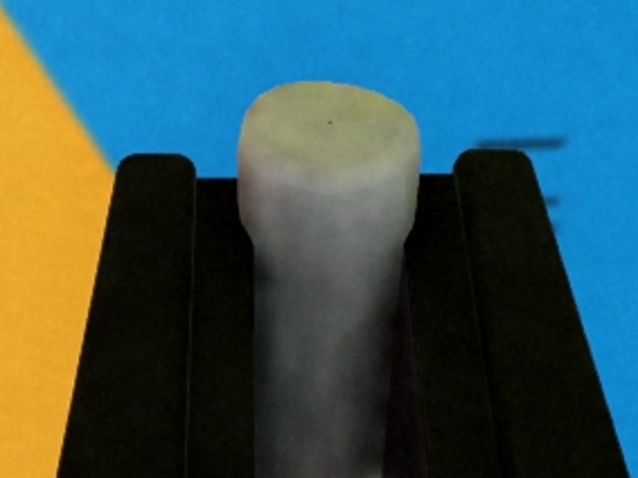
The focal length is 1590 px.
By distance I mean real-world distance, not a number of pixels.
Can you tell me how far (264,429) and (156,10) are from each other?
55 mm

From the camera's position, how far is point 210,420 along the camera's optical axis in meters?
0.071

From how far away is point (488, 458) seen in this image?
0.070 metres

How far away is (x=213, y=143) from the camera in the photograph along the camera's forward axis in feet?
0.476

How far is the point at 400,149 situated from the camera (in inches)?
3.03

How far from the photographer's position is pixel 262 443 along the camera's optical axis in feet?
0.298

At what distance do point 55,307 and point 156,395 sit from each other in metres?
0.090

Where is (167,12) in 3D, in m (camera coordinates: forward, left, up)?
(0.135, 0.013, 0.019)

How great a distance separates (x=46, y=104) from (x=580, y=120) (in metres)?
0.048

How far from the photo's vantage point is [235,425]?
0.071 metres

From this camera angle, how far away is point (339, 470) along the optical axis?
0.090 m

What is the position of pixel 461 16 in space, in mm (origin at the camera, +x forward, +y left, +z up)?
(136, -12, 19)

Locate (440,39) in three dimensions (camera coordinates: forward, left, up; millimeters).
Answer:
(138, -11, 17)

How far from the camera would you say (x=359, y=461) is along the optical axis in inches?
3.56

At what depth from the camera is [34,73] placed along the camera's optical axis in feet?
0.454

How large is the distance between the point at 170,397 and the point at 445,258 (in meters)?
0.016
